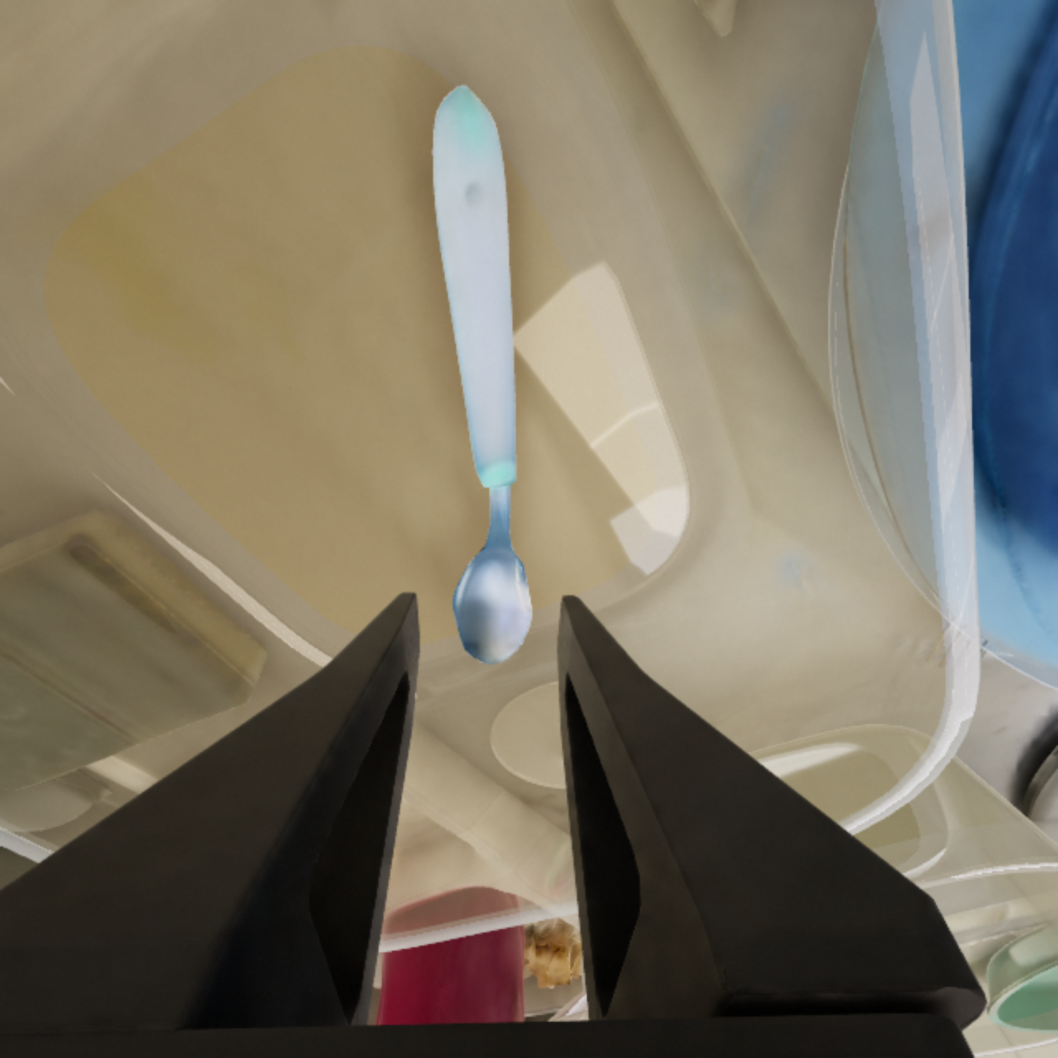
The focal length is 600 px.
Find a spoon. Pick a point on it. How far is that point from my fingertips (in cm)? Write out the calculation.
Where the fingertips would meet: at (489, 617), depth ≈ 11.8 cm
Spoon: at (495, 584), depth ≈ 18.4 cm
Ahead = object depth - fingertip depth = 18.4 - 11.8 = 6.6 cm
Right of the fingertips ≈ -0.3 cm
Down from the fingertips ≈ 0.0 cm
Total distance = sqrt(ahead^2 + right^2 + down^2) = sqrt(6.6^2 + (-0.3)^2 + 0.0^2) = 6.6 cm
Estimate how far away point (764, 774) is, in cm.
6.1
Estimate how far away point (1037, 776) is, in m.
0.255
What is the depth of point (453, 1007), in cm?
23.7
